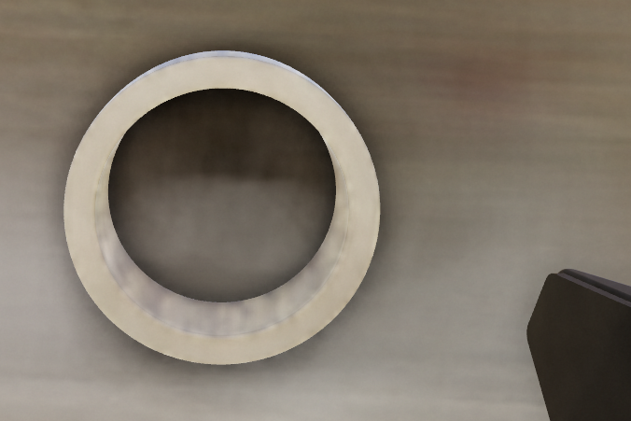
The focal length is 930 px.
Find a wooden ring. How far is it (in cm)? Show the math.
Location: (175, 337)
Endpoints: (111, 320), (333, 98)
Size in pixels = √((333 - 111)² + (320 - 98)²) = 314 px
Physical size ≈ 4.0 cm
Depth = focal length × physical size / size in pixels = 930 × 4.0 / 314 = 11.8 cm
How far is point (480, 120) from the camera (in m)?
0.13
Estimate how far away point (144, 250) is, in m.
0.14
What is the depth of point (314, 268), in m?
0.13
